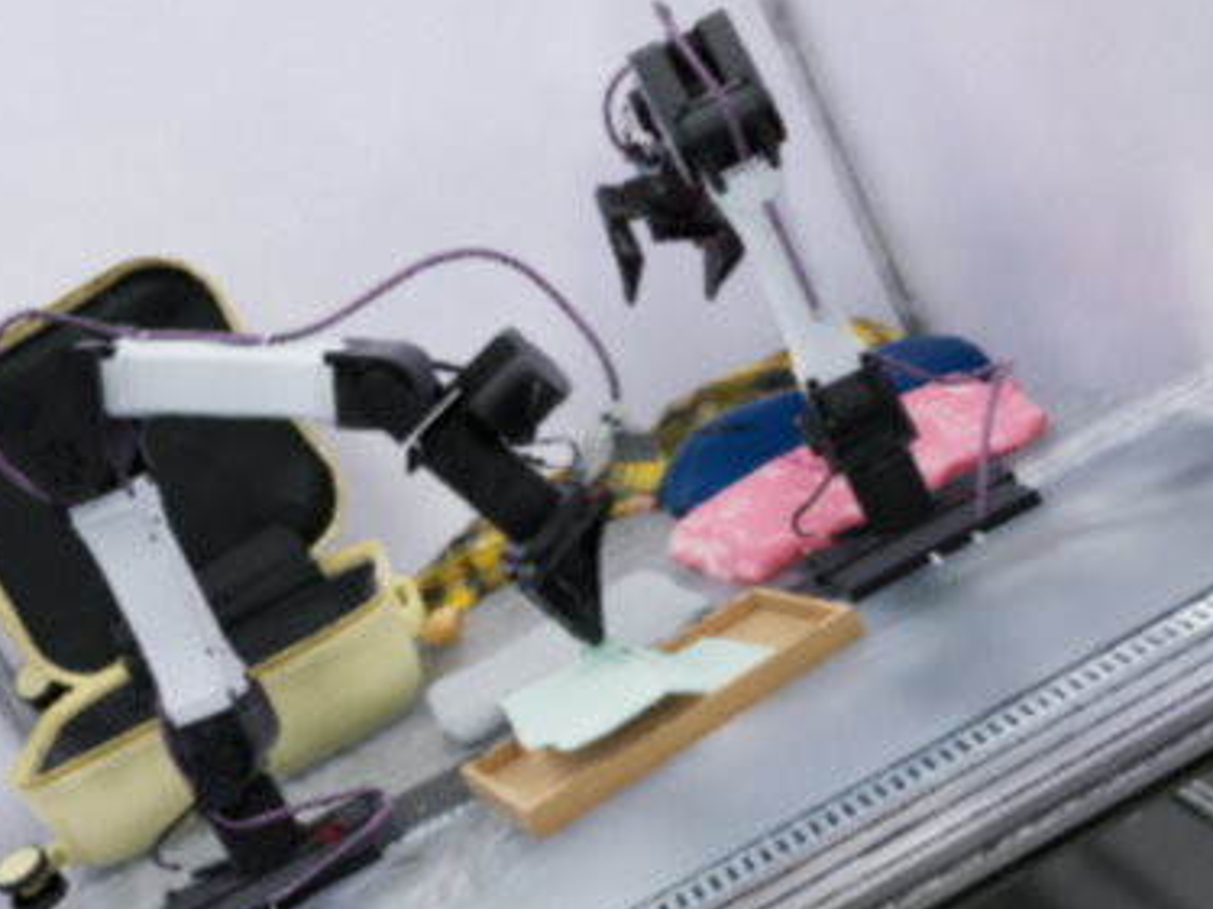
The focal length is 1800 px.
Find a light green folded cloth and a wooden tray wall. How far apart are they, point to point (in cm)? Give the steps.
Light green folded cloth: pixel (593, 677), depth: about 142.4 cm
Wooden tray wall: pixel (839, 629), depth: about 139.5 cm
Offset across the image: about 19.6 cm
Depth offset = 142.4 - 139.5 = 2.9 cm
Total distance = sqrt(offset across the image^2 + depth offset^2) = sqrt(19.6^2 + 2.9^2) = 19.8 cm
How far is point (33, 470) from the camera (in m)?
1.382
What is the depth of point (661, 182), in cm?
183.6
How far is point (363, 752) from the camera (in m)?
1.764
